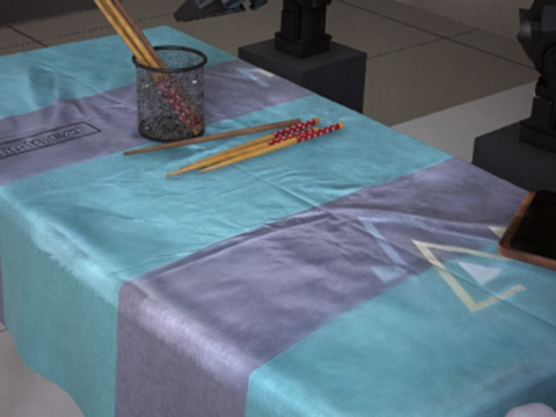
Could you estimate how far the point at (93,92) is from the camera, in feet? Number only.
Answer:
5.3
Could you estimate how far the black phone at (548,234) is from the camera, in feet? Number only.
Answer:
4.1
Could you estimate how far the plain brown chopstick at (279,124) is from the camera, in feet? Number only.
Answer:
5.0
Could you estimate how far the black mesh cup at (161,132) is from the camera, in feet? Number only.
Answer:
4.8
